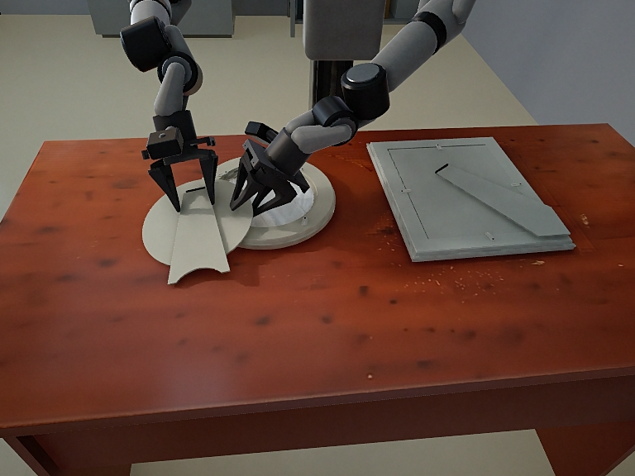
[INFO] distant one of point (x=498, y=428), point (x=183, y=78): Point (x=498, y=428).
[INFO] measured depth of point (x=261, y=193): 29.4 inches.
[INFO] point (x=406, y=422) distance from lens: 32.6 inches.
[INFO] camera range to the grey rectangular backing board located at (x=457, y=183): 32.8 inches.
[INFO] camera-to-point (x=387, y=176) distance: 33.4 inches.
